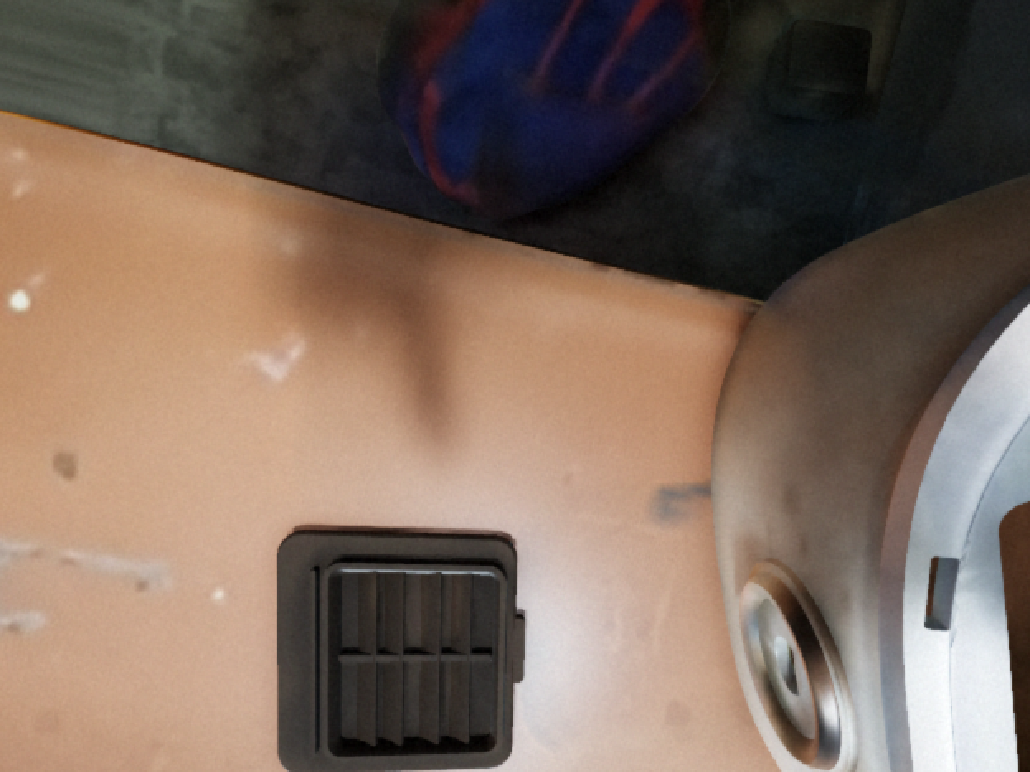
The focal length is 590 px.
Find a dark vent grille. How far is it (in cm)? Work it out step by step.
Pixel: (421, 627)
Opposite edges: (277, 652), (524, 652)
Size in pixels = 524 - 277 = 247 px
Real size: about 7.5 cm
Distance = focal length * real size / size in pixels = 590 * 7.5 / 247 = 17.9 cm
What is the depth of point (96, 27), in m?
0.74
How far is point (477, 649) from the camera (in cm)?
18.9
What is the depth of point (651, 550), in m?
0.19
